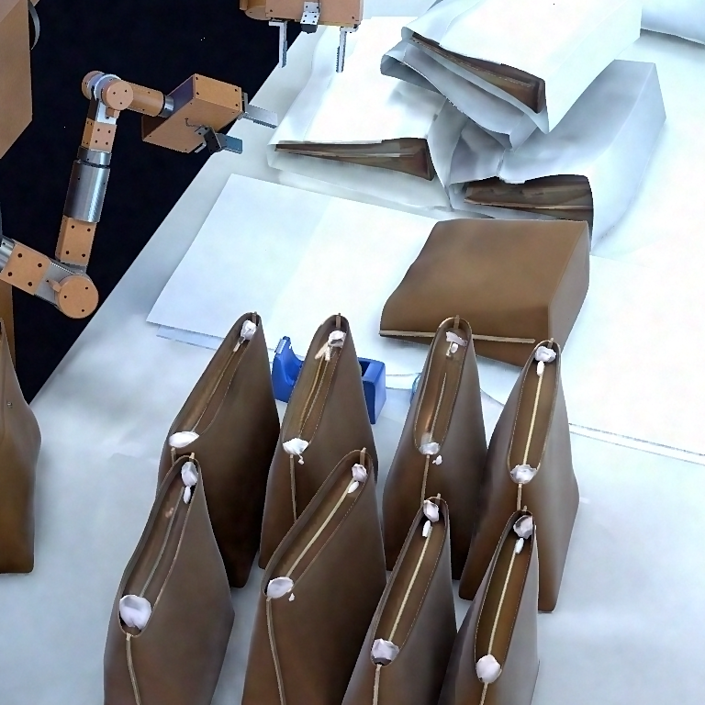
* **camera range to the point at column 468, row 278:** 4.48 m
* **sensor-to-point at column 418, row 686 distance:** 3.75 m
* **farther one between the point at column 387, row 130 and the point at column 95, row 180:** the point at column 387, row 130
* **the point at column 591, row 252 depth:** 4.75 m
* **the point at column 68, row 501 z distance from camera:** 4.23 m
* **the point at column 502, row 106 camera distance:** 4.72 m
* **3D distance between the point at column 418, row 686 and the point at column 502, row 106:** 1.35 m
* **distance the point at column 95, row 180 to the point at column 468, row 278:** 0.76 m
